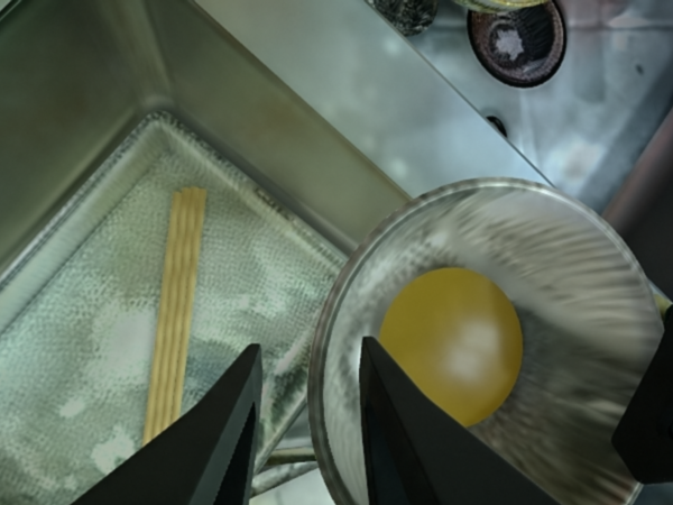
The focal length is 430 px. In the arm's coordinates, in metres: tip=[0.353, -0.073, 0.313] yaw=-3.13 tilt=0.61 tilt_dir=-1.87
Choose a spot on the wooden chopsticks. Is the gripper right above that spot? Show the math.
Wooden chopsticks: at (185, 330)
Where the gripper would land: (250, 301)
Error right in the image ≈ -0.049 m
Error up in the image ≈ -0.021 m
Image right, in the arm's axes = (cos(yaw), sin(yaw)) = (cos(-3.13), sin(-3.13)) = (-1.000, -0.012)
Image up, in the arm's axes = (-sin(yaw), cos(yaw)) = (0.012, -1.000)
Move = error right · image right + error up · image up = -0.049 · (-1.000, -0.012) + (-0.021) · (0.012, -1.000) = (0.049, 0.022) m
Goal = tip + move = (0.353, -0.073) + (0.049, 0.022) = (0.402, -0.051) m
Length of the move = √(0.049² + 0.022²) = 0.054 m
Lined up (within 0.02 m)? 0.054 ≥ 0.02, so no
